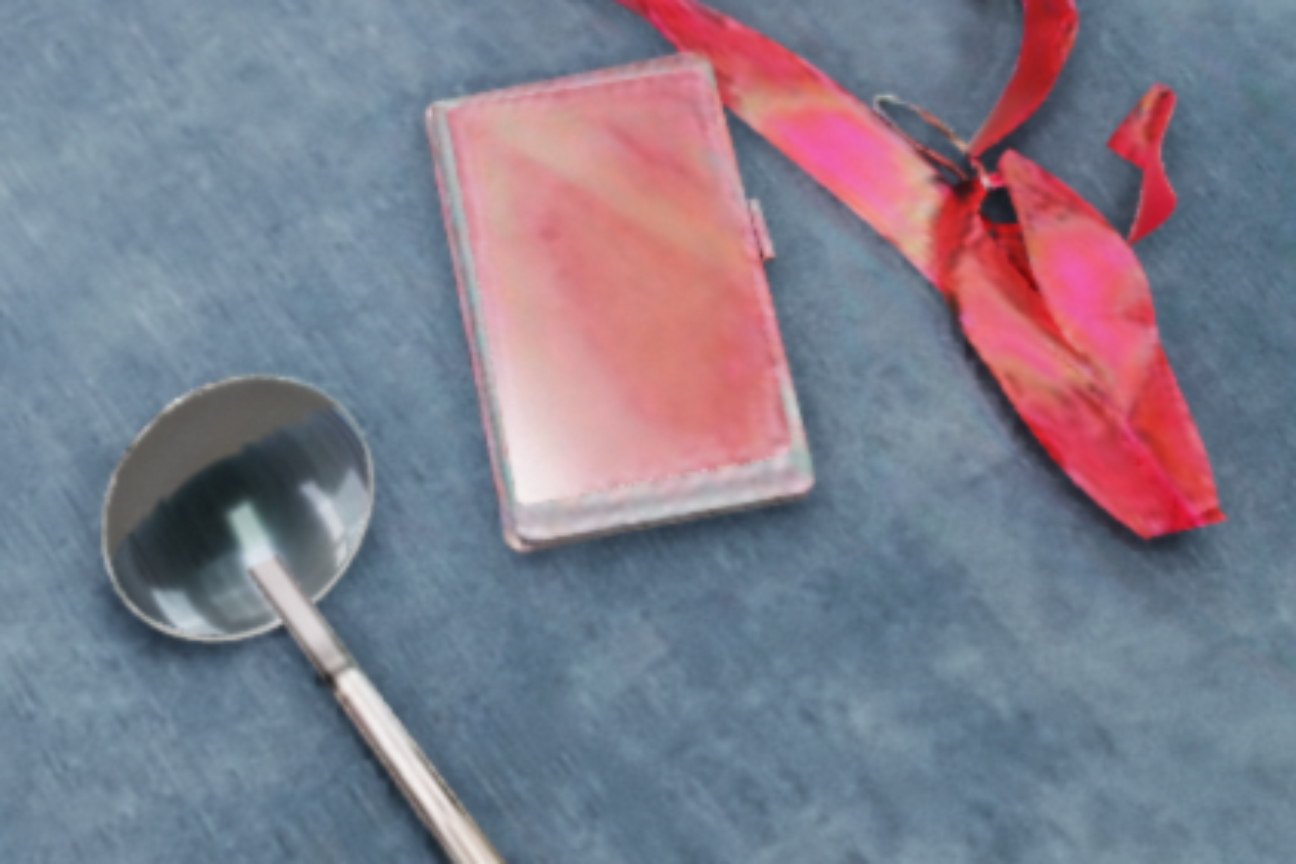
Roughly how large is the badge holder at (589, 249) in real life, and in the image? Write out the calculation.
Actual span ≈ 12.9 cm
Edge pixels: (576, 73), (663, 523)
Span in pixels = √((663 − 576)² + (523 − 73)²) = 458 px
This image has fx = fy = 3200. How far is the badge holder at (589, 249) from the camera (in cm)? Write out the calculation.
Depth = focal length × actual span ÷ span in pixels = 3200 × 12.9 ÷ 458 = 90.1 cm
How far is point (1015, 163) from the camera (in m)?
0.881
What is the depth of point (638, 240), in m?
0.862
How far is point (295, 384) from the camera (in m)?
0.797
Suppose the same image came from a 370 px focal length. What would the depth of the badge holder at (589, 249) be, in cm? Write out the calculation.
Depth = focal length × actual span ÷ span in pixels = 370 × 12.9 ÷ 458 = 10.4 cm
